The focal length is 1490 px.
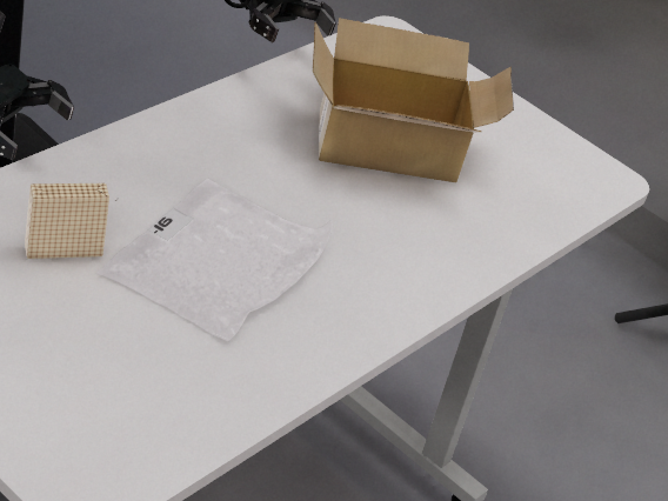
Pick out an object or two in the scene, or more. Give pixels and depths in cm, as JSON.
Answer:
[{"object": "beige plaid box", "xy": [72, 211], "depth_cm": 195.0}, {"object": "clear bubble wrap", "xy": [220, 269], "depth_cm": 204.0}, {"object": "brown cardboard box", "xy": [419, 85], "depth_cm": 235.1}]

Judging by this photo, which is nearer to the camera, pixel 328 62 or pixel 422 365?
pixel 328 62

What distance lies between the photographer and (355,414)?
3.02 m

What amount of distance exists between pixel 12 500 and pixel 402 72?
3.185 feet

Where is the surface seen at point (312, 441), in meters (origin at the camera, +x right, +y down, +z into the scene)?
(-0.043, 0.374, 2.935)

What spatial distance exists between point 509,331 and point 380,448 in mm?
507

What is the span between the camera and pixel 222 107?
2.34m

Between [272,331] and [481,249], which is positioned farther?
[481,249]

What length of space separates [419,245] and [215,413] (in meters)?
0.47

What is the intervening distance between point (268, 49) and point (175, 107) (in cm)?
173.6

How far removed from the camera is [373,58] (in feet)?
7.65

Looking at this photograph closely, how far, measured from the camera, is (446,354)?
320.6 centimetres

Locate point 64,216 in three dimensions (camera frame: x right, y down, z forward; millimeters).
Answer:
(-352, -44, 1953)

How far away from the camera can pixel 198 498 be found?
9.089ft

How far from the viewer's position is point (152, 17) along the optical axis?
4035 mm

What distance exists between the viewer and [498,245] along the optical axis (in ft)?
7.24

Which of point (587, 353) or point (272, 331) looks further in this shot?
point (587, 353)

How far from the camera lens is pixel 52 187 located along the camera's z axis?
1944 millimetres
